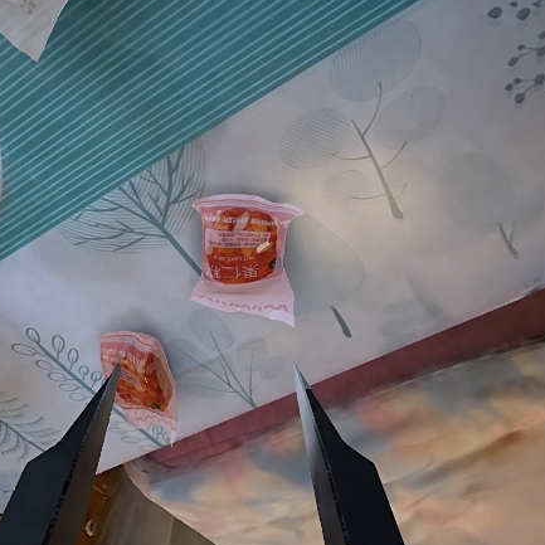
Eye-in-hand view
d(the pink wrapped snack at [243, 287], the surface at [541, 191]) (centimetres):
17.8
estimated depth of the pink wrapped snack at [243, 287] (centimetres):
19.8
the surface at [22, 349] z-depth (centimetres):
23.2
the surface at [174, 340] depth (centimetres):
24.4
